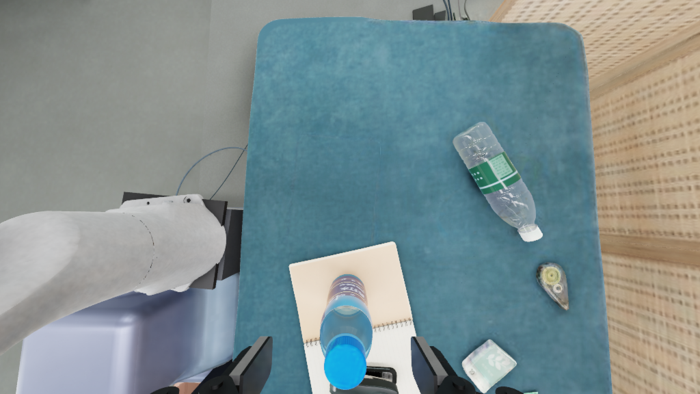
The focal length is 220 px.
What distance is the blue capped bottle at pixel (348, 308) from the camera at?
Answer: 0.266 m
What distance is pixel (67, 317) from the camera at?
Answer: 0.394 m
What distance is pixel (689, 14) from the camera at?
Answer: 0.513 m
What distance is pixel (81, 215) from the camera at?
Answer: 0.235 m
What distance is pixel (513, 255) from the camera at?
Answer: 0.425 m
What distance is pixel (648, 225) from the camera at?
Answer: 0.550 m
